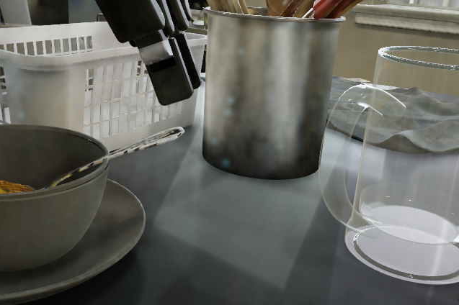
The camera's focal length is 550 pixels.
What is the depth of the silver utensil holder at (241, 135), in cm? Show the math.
Real size ≈ 15.8 cm
Edge pixels: (255, 178), (274, 16)
Size in the image = √((274 − 255)² + (178 − 16)²) = 163 px
Distance = focal length × real size / size in the image = 550 × 15.8 / 163 = 53.3 cm
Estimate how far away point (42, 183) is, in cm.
43.5
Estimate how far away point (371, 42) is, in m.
1.338
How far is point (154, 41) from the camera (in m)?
0.316
